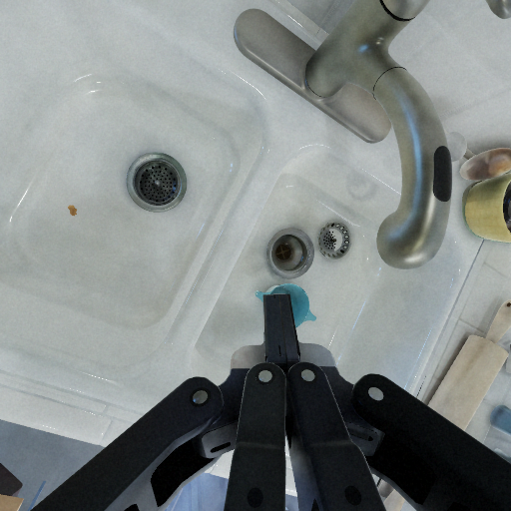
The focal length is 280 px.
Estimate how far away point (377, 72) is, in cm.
25.5
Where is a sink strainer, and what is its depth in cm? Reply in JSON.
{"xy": [326, 248], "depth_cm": 64.1}
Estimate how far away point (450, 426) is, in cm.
6.9
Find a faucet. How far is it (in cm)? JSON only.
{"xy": [348, 41], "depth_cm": 28.2}
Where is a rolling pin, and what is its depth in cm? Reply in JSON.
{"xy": [465, 382], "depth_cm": 45.0}
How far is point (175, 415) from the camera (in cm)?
7.2
